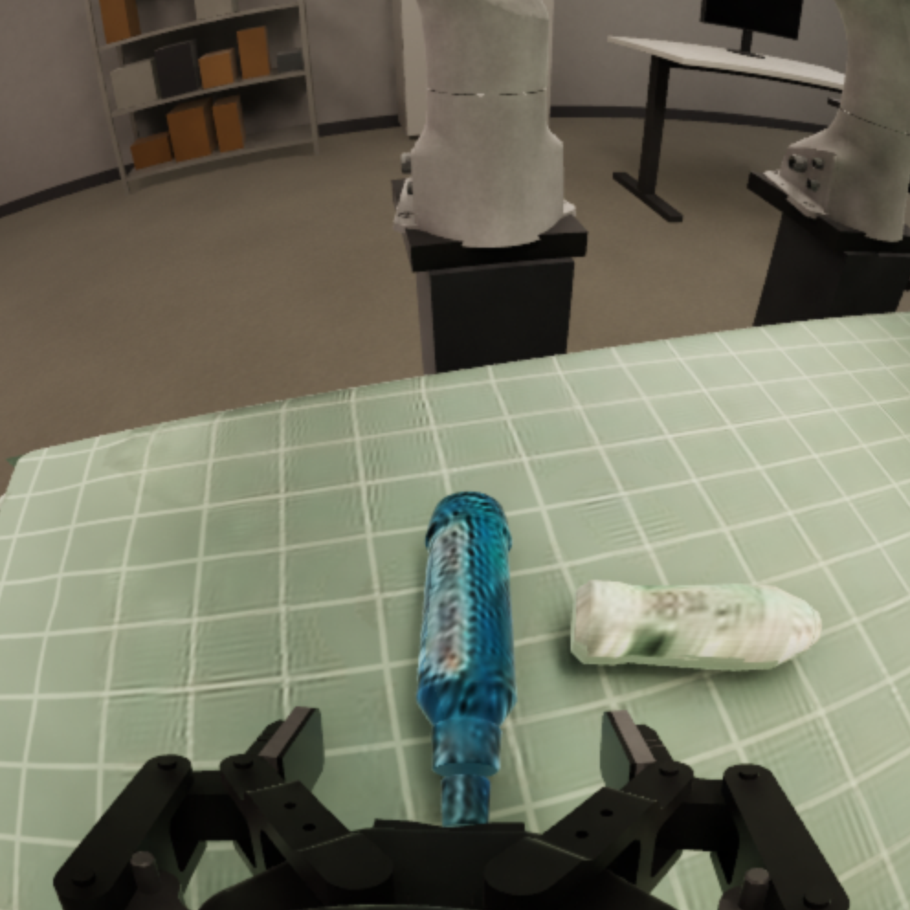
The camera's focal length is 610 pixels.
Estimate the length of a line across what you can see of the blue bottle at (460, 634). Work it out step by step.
Actual size ~ 3.9 cm
Edge pixels: (420, 634), (513, 634)
Size in pixels = 513 - 420 = 93 px
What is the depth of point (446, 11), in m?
0.400
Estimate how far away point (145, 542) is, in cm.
31.5
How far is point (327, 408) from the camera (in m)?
0.399
